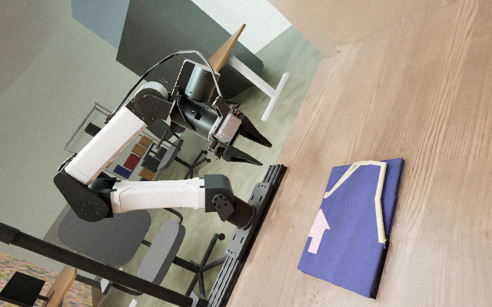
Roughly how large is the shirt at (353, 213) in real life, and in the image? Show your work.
Actual size ≈ 21.7 cm
Endpoints: (336, 285), (367, 160)
Apparent size = √((367 - 336)² + (285 - 160)²) = 129 px
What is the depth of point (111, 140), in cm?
55.1
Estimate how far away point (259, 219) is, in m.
0.693
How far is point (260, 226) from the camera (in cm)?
69.4
